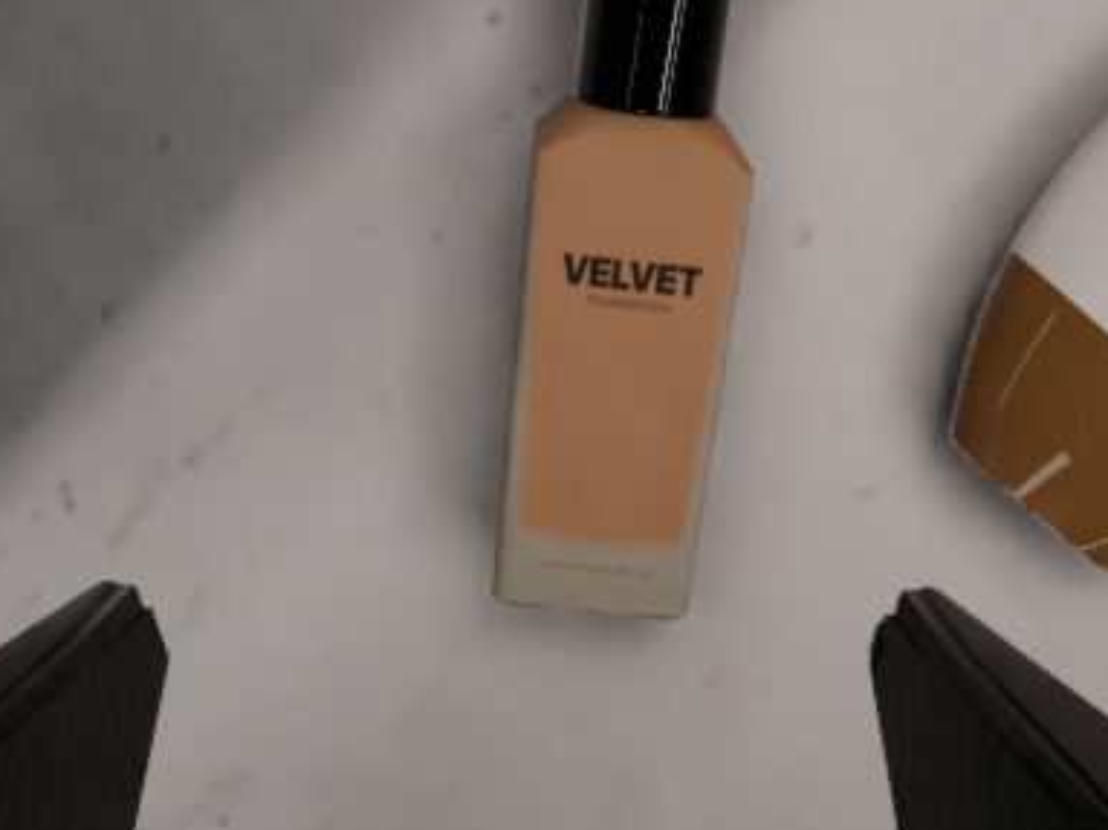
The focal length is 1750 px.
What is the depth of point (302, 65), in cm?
24.4
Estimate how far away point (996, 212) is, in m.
0.254
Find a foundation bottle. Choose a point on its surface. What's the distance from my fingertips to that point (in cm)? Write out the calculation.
Where the fingertips would meet: pixel (508, 594), depth ≈ 14.2 cm
Foundation bottle: pixel (635, 443), depth ≈ 23.5 cm
Forward = object depth - fingertip depth = 23.5 - 14.2 = 9.3 cm
Right of the fingertips ≈ 1.2 cm
Down from the fingertips ≈ -1.7 cm
Distance = sqrt(forward^2 + right^2 + down^2) = sqrt(9.3^2 + 1.2^2 + (-1.7)^2) = 9.5 cm
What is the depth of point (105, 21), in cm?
24.1
